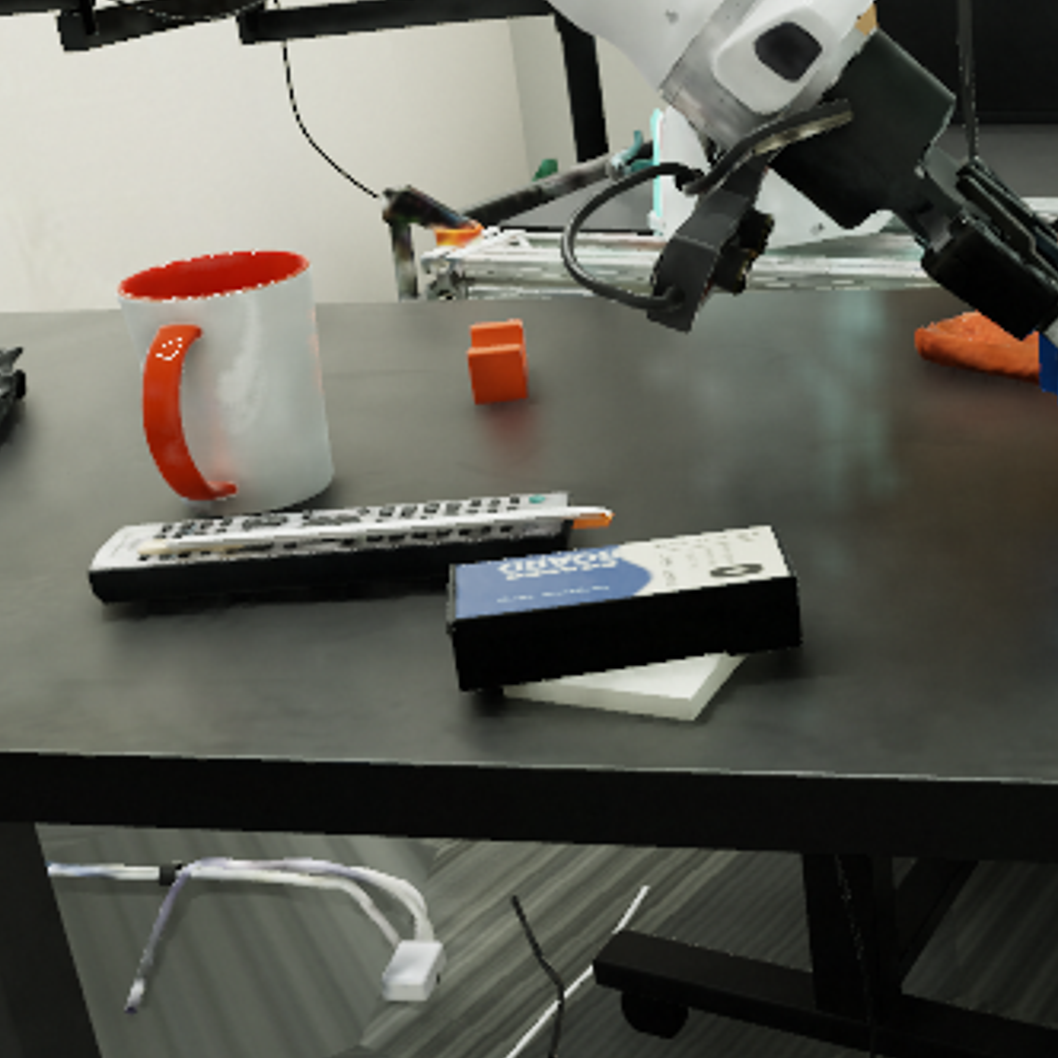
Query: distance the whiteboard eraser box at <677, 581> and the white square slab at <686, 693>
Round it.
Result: 2 inches
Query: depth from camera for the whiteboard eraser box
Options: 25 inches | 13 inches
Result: 25 inches
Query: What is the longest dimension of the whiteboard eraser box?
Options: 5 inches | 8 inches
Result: 5 inches
